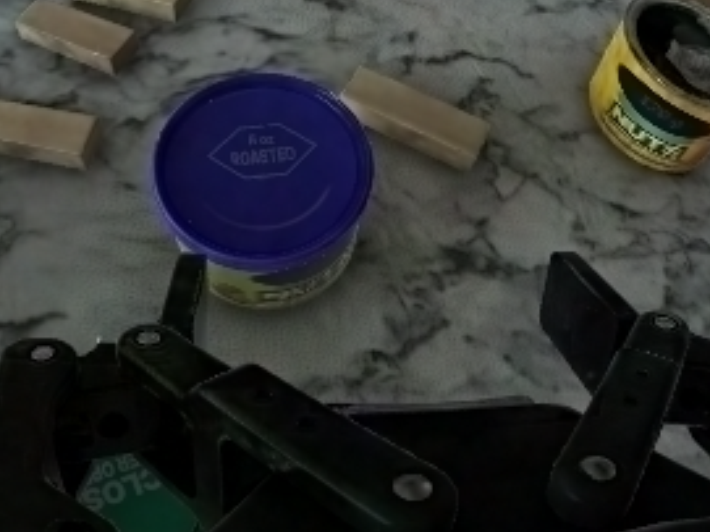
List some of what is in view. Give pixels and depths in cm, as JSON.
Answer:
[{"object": "wooden block", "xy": [98, 48], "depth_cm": 33.3}, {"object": "blue lid", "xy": [273, 142], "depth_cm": 25.8}]

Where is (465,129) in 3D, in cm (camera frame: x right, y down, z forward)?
(5.6, -6.8, 33.0)

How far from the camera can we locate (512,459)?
94 mm

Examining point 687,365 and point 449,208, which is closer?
point 687,365

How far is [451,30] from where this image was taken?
0.380m

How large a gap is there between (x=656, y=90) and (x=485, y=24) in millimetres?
123

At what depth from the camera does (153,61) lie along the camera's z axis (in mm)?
351

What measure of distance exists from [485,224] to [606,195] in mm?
73

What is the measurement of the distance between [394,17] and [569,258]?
265mm

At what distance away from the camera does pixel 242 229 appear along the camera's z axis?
0.795 ft

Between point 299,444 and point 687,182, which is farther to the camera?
point 687,182

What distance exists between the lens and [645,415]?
0.307ft

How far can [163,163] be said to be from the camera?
0.816ft

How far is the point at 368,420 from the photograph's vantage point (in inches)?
4.00

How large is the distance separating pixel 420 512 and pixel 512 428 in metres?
0.031

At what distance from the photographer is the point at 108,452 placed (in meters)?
0.112

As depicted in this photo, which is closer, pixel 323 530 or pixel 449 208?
pixel 323 530

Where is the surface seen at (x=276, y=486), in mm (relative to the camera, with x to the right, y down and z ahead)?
(-10, 30, 87)
